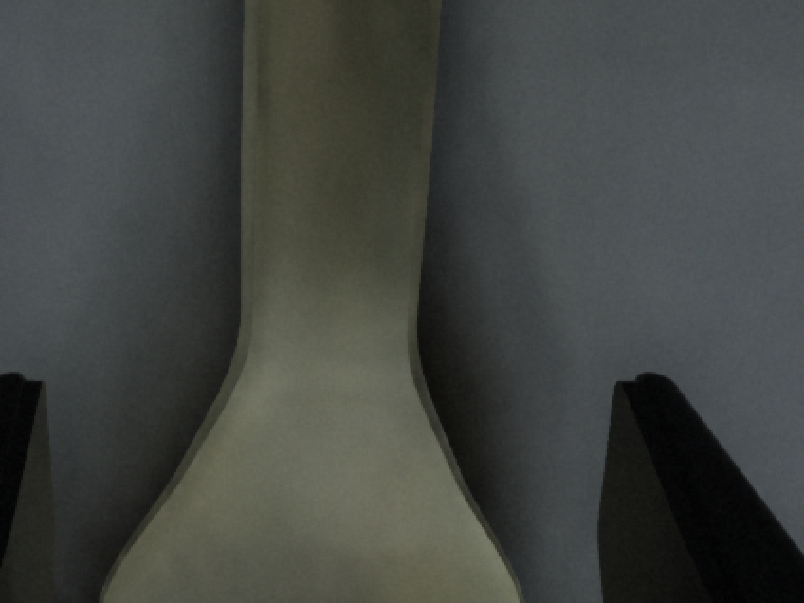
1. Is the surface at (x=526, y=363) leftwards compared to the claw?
nope
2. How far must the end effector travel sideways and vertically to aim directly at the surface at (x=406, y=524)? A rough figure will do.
0.01 metres to the right and 0.02 metres down, then it's aligned.
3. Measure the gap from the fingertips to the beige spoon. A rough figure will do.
It's 0.03 metres.
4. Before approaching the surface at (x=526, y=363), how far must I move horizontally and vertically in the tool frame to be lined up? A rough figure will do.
Aligning the claw with the surface at (x=526, y=363) in the gripper's frame takes 0.02 metres to the right and 0.01 metres down.
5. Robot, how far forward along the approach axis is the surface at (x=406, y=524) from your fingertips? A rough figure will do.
I'd say 0.02 metres.
